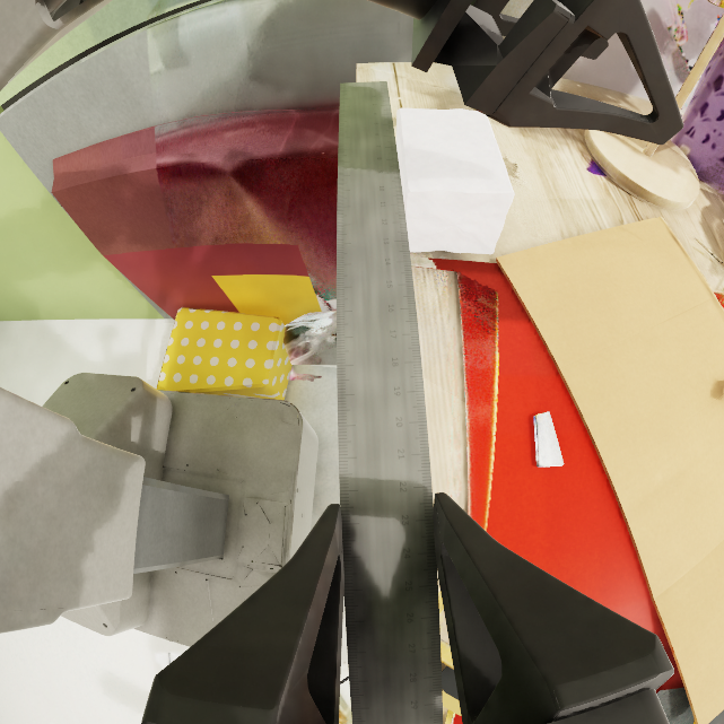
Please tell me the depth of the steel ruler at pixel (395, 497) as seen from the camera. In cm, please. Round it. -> 11 cm
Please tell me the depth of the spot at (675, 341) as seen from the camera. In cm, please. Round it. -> 20 cm
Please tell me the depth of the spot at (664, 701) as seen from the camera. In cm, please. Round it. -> 12 cm
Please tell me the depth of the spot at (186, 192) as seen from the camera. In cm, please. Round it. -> 54 cm
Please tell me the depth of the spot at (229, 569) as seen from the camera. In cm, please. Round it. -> 63 cm
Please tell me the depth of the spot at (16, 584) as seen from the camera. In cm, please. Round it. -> 19 cm
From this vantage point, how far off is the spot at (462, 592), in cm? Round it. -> 9 cm
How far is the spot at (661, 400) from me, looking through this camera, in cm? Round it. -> 19 cm
